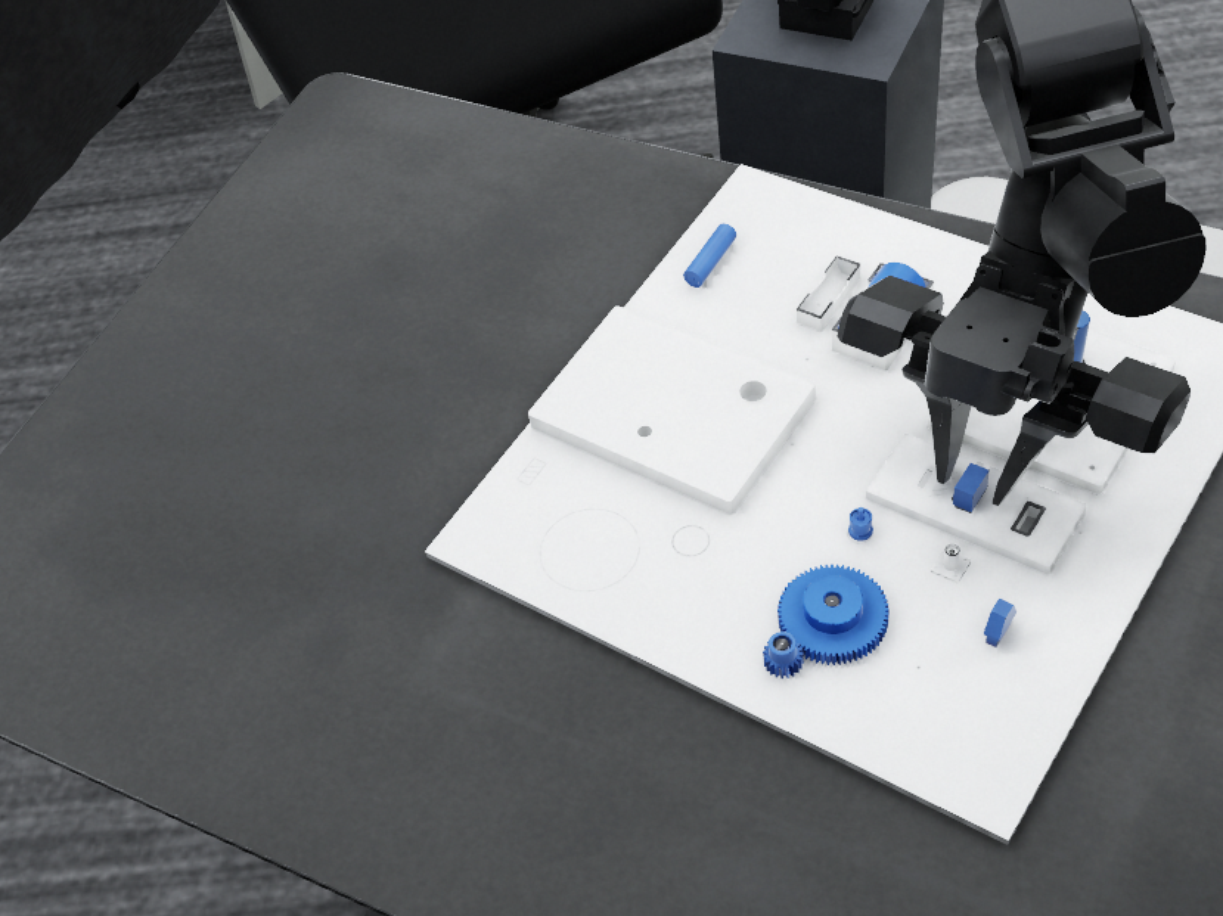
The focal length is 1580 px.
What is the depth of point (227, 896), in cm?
169.5
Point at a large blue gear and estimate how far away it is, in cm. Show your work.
Location: (869, 609)
Endpoints: (777, 614), (889, 614)
Apparent size = 889 - 777 = 112 px
True size ≈ 6.2 cm
Distance = focal length · true size / apparent size = 1580 · 6.2 / 112 = 87.5 cm
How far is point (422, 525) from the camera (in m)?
0.995
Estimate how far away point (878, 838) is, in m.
0.834
